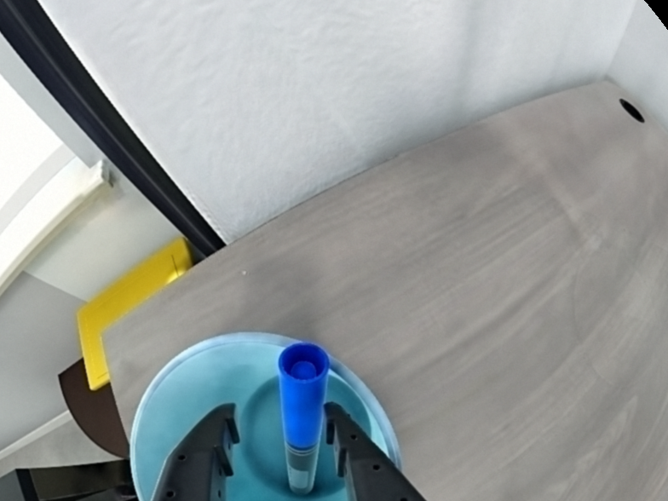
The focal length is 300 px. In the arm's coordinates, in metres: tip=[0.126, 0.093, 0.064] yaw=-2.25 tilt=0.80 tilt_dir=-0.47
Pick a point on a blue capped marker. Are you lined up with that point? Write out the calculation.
Blue capped marker: at (297, 474)
Going straight down, the gripper lands at: (319, 400)
Offset right in the image: about -0.005 m
Offset up in the image: about -0.035 m
Image right, in the arm's axes = (cos(yaw), sin(yaw)) = (cos(-2.25), sin(-2.25)) = (-0.628, -0.778)
Image up, in the arm's axes = (-sin(yaw), cos(yaw)) = (0.778, -0.628)
Move = offset right * image right + offset up * image up = -0.005 * (-0.628, -0.778) + (-0.035) * (0.778, -0.628) = (-0.024, 0.026) m
Target = tip + move = (0.126, 0.093) + (-0.024, 0.026) = (0.102, 0.119) m
Length of the move = sqrt((-0.024)^2 + 0.026^2) = 0.035 m
Lined up (within 0.02 m)? 0.035 >= 0.02, so no
